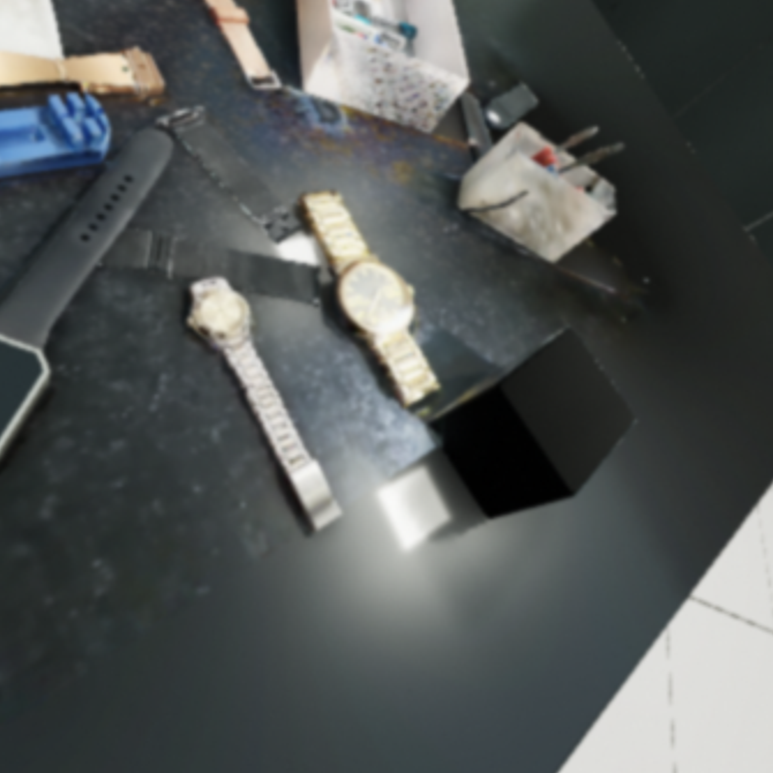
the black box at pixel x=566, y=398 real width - 4 inches
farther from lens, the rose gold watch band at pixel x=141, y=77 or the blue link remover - the rose gold watch band
